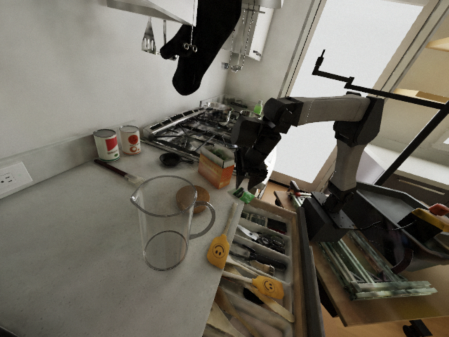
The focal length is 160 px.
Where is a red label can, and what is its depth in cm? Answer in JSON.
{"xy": [109, 142], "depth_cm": 61.9}
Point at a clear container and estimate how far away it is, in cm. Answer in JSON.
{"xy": [171, 204], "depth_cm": 40.9}
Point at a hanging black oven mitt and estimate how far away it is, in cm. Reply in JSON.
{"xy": [217, 27], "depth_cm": 55.1}
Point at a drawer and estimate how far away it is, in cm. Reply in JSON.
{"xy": [308, 298], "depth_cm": 44.0}
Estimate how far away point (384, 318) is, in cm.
53.8
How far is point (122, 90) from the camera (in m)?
0.704
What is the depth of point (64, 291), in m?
0.317
